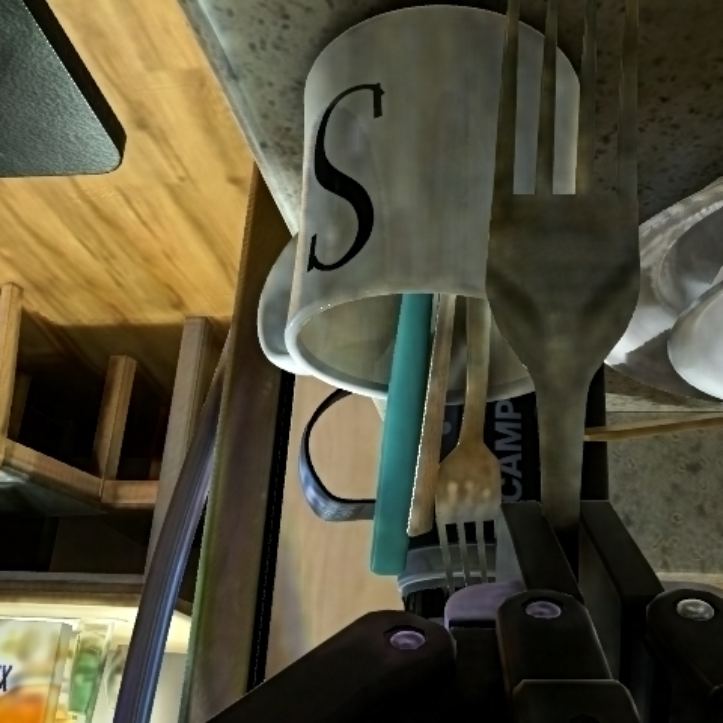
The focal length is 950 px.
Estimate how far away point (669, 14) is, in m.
0.300
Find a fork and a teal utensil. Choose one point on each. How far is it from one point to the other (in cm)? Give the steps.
Fork: at (576, 267), depth ≈ 16.0 cm
Teal utensil: at (419, 333), depth ≈ 33.1 cm
Offset in the image plane ≈ 1.9 cm
Depth offset = 33.1 - 16.0 = 17.1 cm
Total distance = √(offset in the image plane² + depth offset²) = √(1.9² + 17.1²) = 17.2 cm
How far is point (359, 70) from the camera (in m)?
0.299
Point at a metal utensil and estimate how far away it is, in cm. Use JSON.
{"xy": [463, 485], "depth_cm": 35.1}
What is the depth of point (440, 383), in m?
0.332
